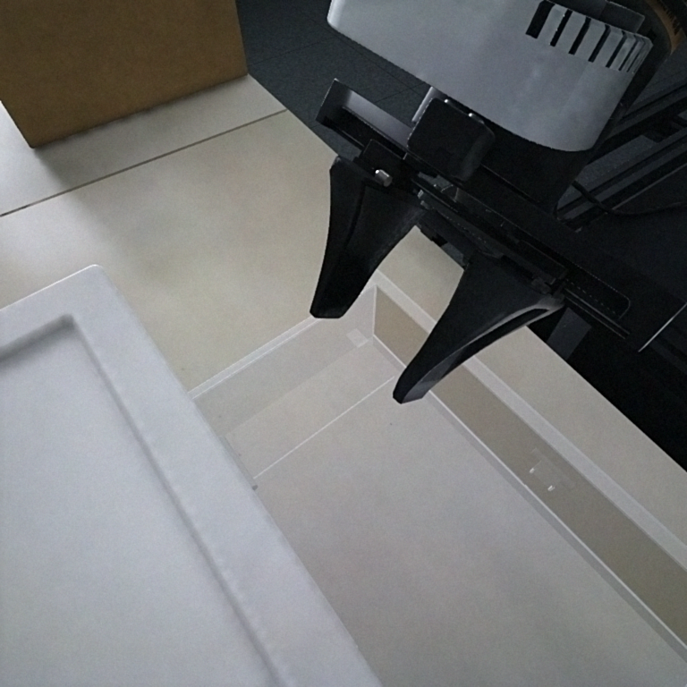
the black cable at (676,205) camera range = 22in.
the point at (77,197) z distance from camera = 23in.
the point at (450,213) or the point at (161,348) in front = The point at (450,213).
